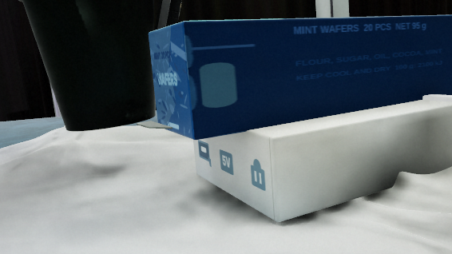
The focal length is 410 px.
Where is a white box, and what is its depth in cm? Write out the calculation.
Position in the image: (429, 128)
Edges: (328, 116), (344, 201)
Size in pixels = √((344 − 328)² + (201 − 116)²) = 86 px
Physical size ≈ 4.4 cm
Depth = focal length × physical size / size in pixels = 410 × 4.4 / 86 = 21.0 cm
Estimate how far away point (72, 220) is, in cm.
20.8
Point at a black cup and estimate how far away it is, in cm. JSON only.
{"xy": [97, 36], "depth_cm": 24.9}
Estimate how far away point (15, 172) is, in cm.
31.3
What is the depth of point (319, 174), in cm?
18.7
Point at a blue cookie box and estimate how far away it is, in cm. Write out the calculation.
Position in the image: (257, 54)
Edges: (297, 18), (299, 121)
Size in pixels = √((299 − 297)² + (121 − 18)²) = 103 px
Physical size ≈ 5.1 cm
Depth = focal length × physical size / size in pixels = 410 × 5.1 / 103 = 20.3 cm
